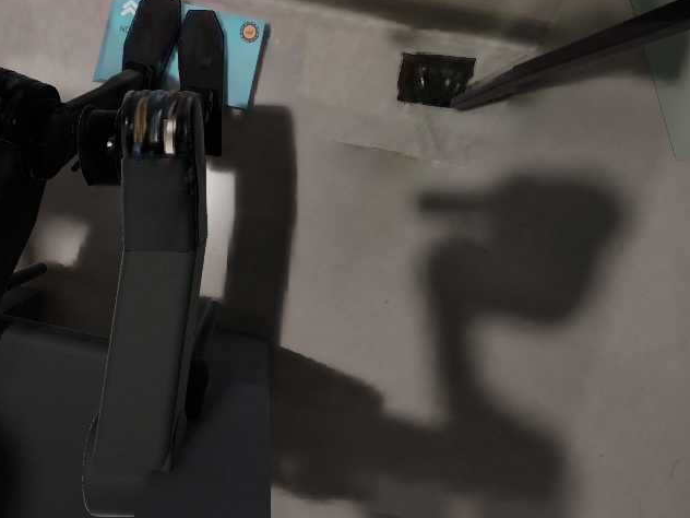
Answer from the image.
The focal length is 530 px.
> How far from the camera would you say the spot at 616,129 is in cm? Reply in plain English.
The camera is 117.0 cm from the spot at 616,129.
> How far from the camera would you say the spot at 13,8 is in cm? Reply in plain English.
The camera is 93.5 cm from the spot at 13,8.
> How far from the camera would you say the spot at 102,220 is in cm? Reply in plain English.
The camera is 102.8 cm from the spot at 102,220.
> How far from the camera would you say the spot at 104,497 is in cm? Reply in plain English.
The camera is 55.9 cm from the spot at 104,497.
